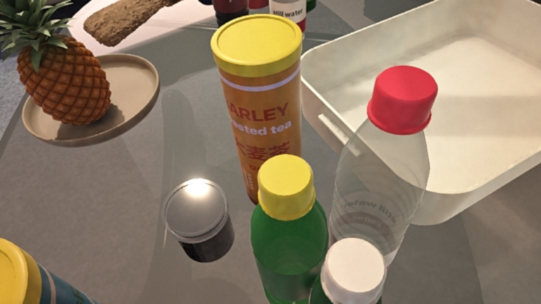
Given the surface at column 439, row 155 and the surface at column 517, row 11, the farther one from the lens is the surface at column 517, row 11.
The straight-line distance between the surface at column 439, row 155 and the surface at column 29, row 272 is 41.0 cm.
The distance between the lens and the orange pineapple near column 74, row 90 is 42.6 cm.
